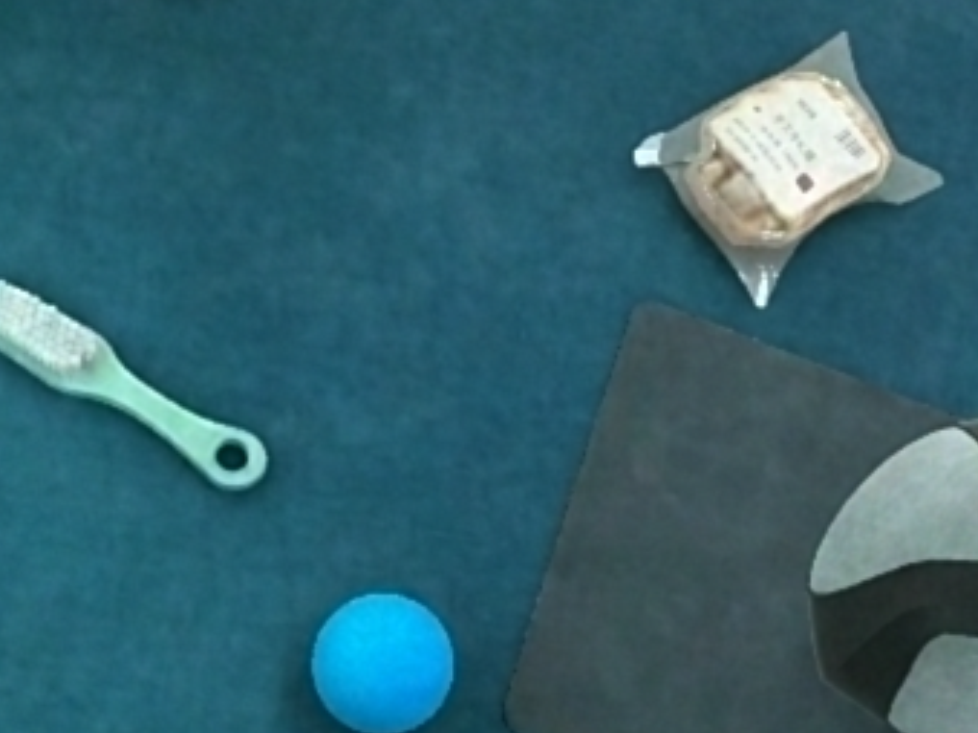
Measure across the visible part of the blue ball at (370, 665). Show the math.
Real span ≈ 6.3 cm
Edge pixels: (312, 665), (452, 665)
Apparent span = 452 - 312 = 140 px
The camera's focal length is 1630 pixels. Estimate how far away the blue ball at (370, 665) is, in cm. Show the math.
Depth = focal length × real span / apparent span = 1630 × 6.3 / 140 = 73.3 cm
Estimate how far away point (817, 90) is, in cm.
86.9
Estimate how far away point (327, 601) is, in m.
0.780
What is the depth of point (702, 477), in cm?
82.8
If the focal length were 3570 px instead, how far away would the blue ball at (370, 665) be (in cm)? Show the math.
Depth = focal length × real span / apparent span = 3570 × 6.3 / 140 = 160.7 cm
